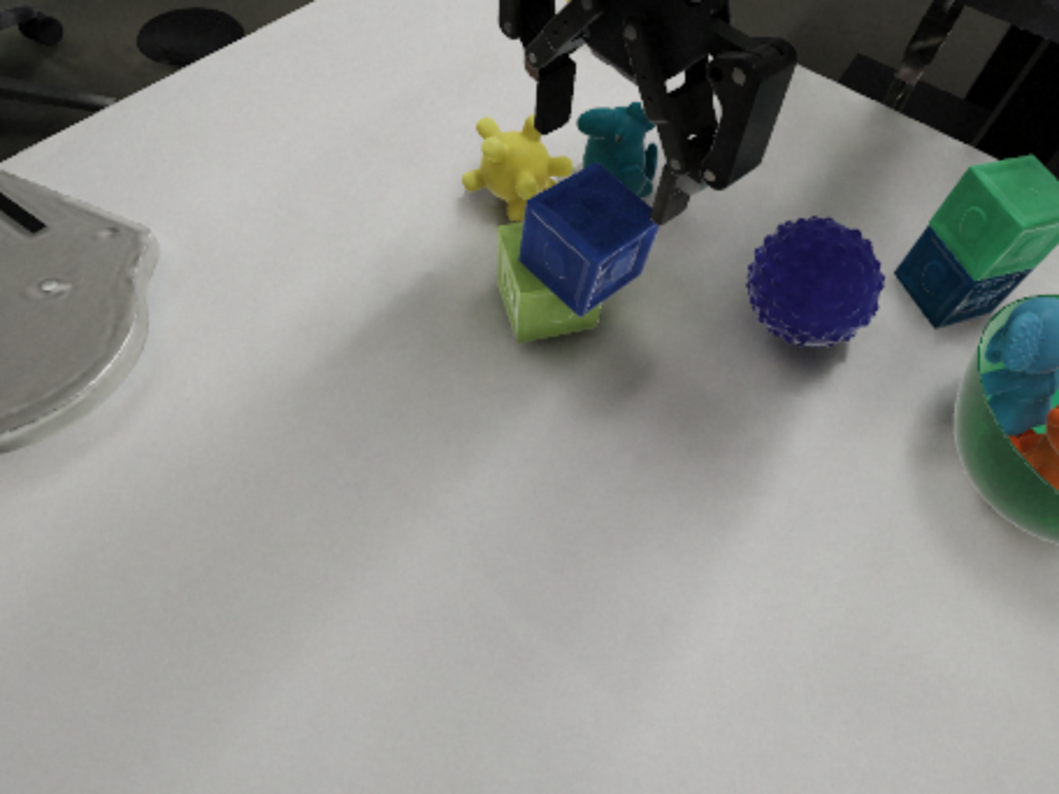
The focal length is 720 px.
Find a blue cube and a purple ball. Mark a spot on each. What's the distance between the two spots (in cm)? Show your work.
Blue cube: pixel (600, 235), depth ≈ 38.0 cm
Purple ball: pixel (802, 289), depth ≈ 42.8 cm
Offset across the image ≈ 12.4 cm
Depth offset = 42.8 - 38.0 = 4.8 cm
Total distance = √(offset across the image² + depth offset²) = √(12.4² + 4.8²) = 13.3 cm
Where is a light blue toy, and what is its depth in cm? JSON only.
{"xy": [1050, 335], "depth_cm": 39.5}
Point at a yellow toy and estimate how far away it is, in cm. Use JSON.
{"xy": [532, 170], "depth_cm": 49.2}
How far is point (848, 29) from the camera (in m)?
1.918
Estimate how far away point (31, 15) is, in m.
1.386
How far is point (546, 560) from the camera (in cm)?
37.8
